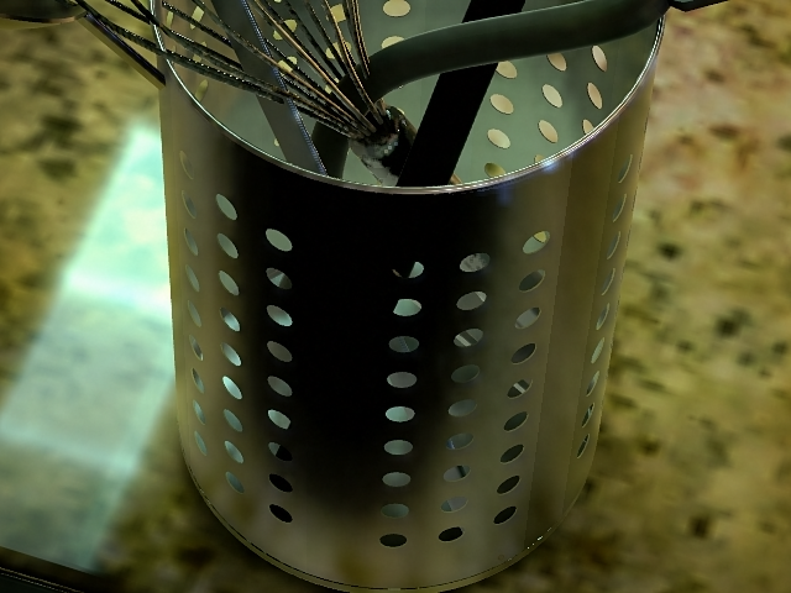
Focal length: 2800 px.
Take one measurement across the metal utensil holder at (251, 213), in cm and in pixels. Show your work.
True size ≈ 11.6 cm
Edge pixels: (171, 325), (619, 299)
Size in pixels = √((619 - 171)² + (325 - 299)²) = 449 px
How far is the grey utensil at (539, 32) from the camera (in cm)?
65.5
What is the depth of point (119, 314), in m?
0.82
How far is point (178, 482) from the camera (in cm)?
78.7
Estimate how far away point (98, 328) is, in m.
0.82
